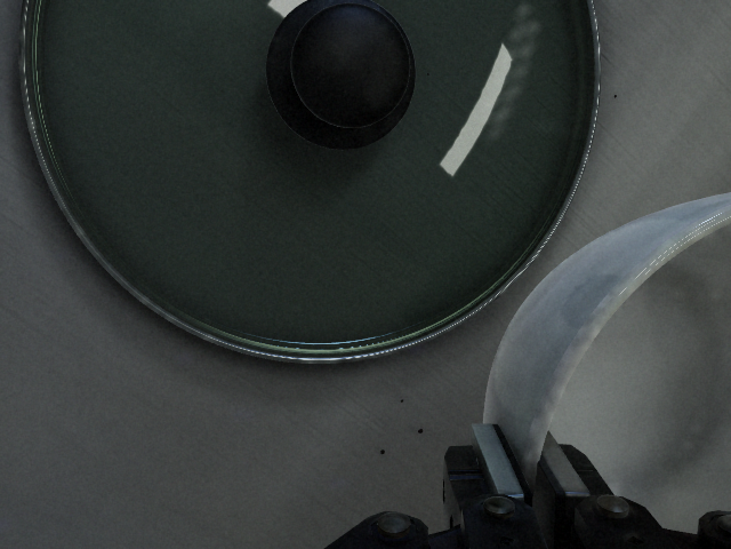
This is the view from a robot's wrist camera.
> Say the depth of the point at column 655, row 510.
around 8.8 inches
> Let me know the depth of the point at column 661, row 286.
around 8.7 inches
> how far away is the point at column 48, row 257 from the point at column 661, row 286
around 9.5 inches
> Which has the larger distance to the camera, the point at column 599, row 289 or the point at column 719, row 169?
the point at column 719, row 169
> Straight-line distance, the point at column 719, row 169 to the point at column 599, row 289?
around 10.2 inches
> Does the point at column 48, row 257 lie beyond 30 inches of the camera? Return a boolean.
false
